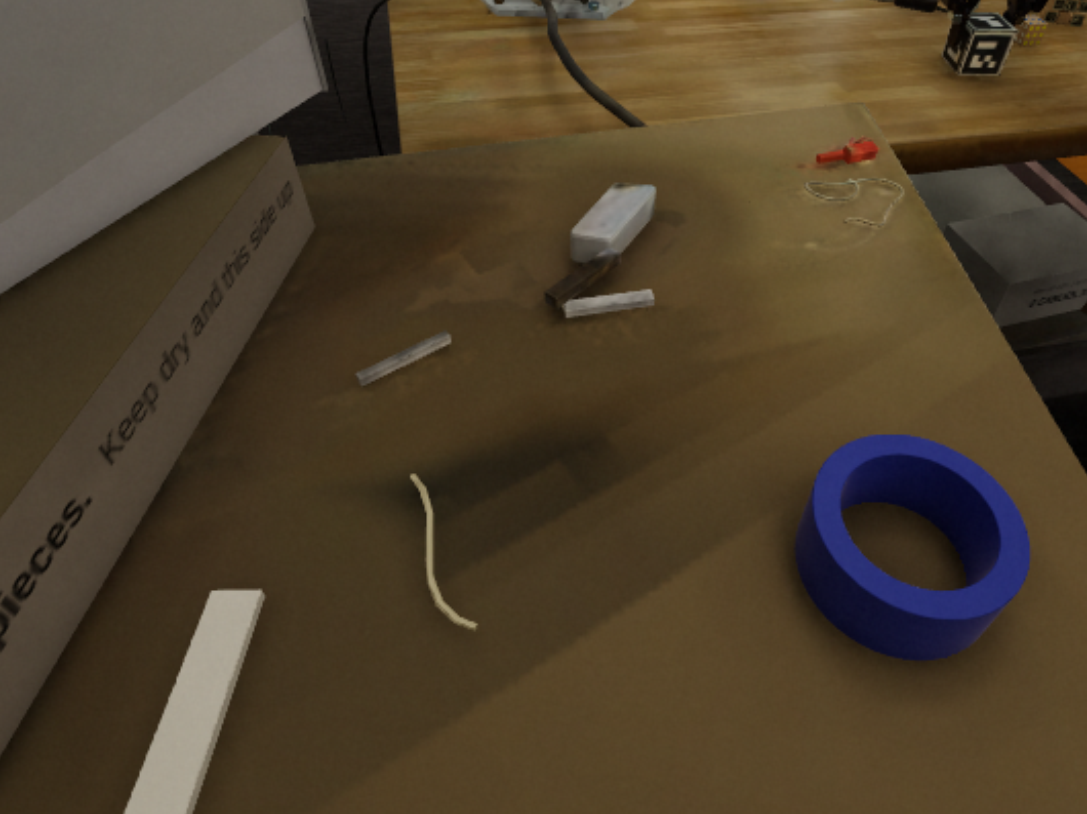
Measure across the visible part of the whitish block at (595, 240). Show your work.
Actual size: about 4.2 cm
Opposite edges: (576, 224), (619, 262)
Size in the image = sqrt((619 - 576)^2 + (262 - 224)^2) = 57 px
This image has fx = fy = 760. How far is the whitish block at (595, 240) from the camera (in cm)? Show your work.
Depth = focal length * actual size / size in the image = 760 * 4.2 / 57 = 56.0 cm
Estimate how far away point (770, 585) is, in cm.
39.1
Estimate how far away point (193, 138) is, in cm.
48.1
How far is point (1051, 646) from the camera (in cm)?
37.4
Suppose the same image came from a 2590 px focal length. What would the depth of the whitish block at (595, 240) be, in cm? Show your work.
Depth = focal length * actual size / size in the image = 2590 * 4.2 / 57 = 190.8 cm
